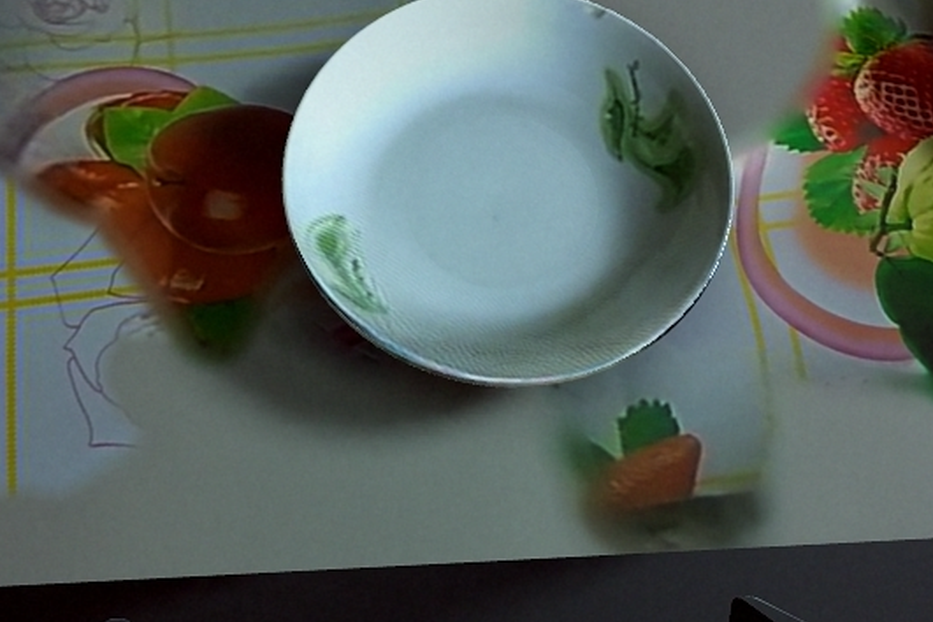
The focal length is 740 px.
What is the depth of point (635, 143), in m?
0.290
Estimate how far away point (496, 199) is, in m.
0.292
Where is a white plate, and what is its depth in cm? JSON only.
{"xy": [549, 113], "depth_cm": 30.0}
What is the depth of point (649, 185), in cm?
28.5
